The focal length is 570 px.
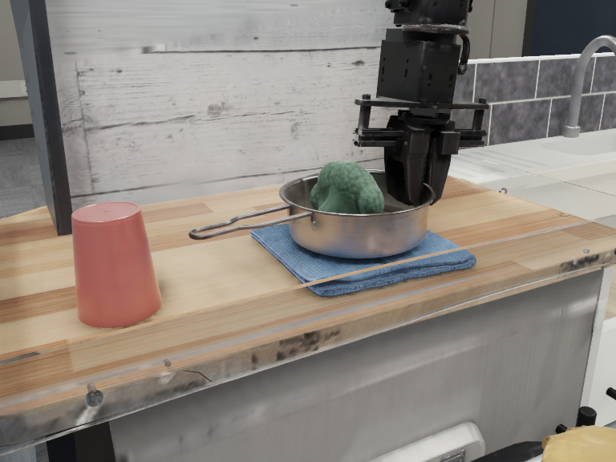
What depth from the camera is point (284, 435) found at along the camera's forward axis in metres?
0.308

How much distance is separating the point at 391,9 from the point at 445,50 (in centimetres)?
4.8

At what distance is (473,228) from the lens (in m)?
0.401

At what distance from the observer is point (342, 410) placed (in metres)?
0.323

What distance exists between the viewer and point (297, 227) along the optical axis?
1.093ft

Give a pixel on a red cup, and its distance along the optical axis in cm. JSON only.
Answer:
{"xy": [119, 277], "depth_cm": 27.0}

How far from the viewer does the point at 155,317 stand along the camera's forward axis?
286mm

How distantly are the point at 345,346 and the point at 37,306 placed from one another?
16.5cm

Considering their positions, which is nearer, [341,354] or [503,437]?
[341,354]

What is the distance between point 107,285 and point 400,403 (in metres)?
0.186

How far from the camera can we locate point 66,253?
1.210 ft

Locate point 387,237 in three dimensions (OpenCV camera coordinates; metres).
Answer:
(0.044, 0.003, 0.315)

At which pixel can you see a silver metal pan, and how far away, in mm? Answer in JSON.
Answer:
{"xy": [389, 237], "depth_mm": 316}

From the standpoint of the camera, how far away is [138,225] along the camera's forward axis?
0.274 meters

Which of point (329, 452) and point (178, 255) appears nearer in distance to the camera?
point (329, 452)

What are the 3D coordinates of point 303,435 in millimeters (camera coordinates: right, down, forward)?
(-2, 113, 315)

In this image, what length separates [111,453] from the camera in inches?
22.25

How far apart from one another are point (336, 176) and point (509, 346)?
16.6 centimetres

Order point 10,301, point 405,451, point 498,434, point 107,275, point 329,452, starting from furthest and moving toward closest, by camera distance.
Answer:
point 498,434
point 405,451
point 329,452
point 10,301
point 107,275
